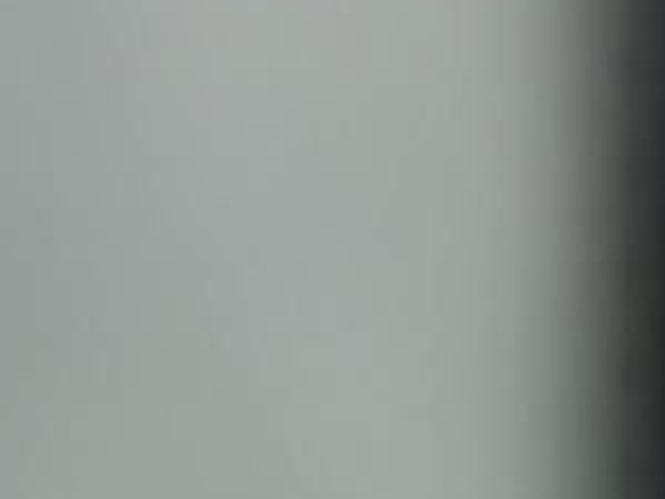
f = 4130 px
The distance from the camera to point (x=495, y=160) is 1.6 m.
The camera is separated from point (x=100, y=9) by 1.5 m.
The camera sees point (x=258, y=355) at a depth of 1.5 m.
Point (x=462, y=304) sits 1.6 m from the camera.
Relative to the camera, point (x=56, y=424) sits at a depth of 1.4 m.
The scene depth at point (x=74, y=143) is 1.5 m.
Measured from the camera, point (x=249, y=29) is 1.5 m away.
